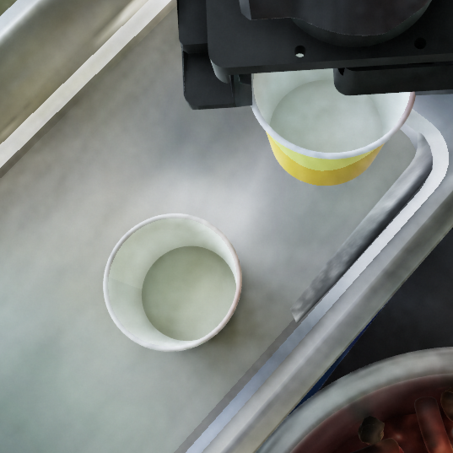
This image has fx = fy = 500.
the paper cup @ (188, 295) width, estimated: 3 inches
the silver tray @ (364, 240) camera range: 15 inches
